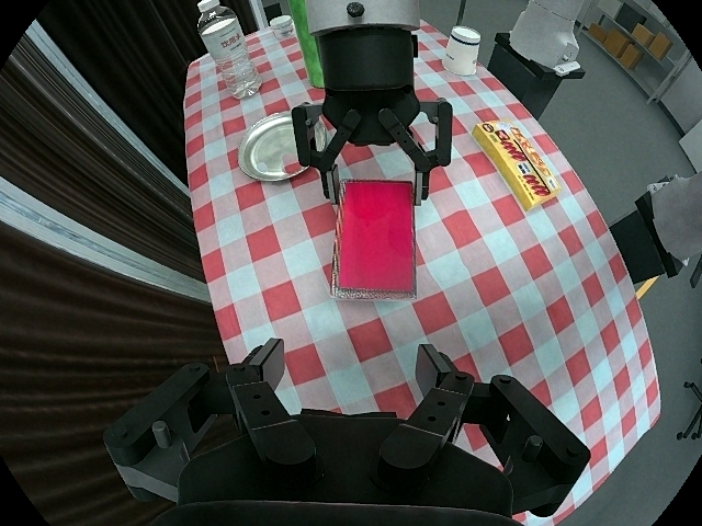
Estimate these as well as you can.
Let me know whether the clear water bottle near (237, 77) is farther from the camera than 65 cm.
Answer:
no
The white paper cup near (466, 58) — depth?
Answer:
37.7 cm
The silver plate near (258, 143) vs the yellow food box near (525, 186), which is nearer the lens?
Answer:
the yellow food box
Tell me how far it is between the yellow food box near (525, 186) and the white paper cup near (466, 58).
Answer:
27.9 cm
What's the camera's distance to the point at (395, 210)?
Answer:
26.6 cm
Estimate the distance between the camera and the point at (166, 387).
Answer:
7.6 cm
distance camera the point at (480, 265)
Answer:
31.3 cm
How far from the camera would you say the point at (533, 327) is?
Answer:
28.4 cm
